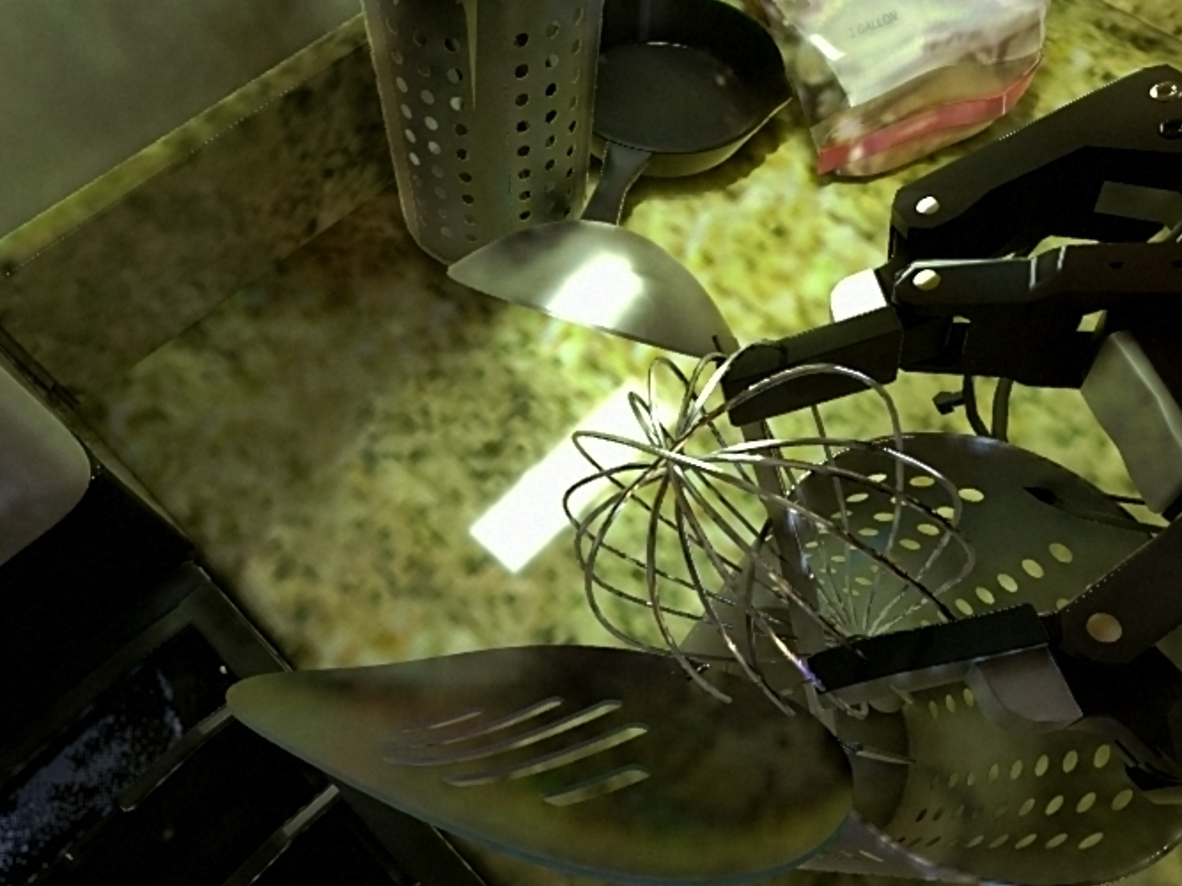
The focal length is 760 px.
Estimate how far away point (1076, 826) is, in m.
0.22
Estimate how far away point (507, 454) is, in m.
0.43
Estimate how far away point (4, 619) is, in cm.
33.4
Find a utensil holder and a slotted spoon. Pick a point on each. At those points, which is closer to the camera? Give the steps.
Utensil holder: at (435, 211), depth ≈ 44.0 cm
Slotted spoon: at (711, 816), depth ≈ 13.0 cm
Depths: 13.0 < 44.0
Closer: slotted spoon
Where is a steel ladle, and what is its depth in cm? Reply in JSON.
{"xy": [628, 300], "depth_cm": 17.7}
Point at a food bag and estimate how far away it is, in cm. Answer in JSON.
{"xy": [901, 59], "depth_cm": 46.9}
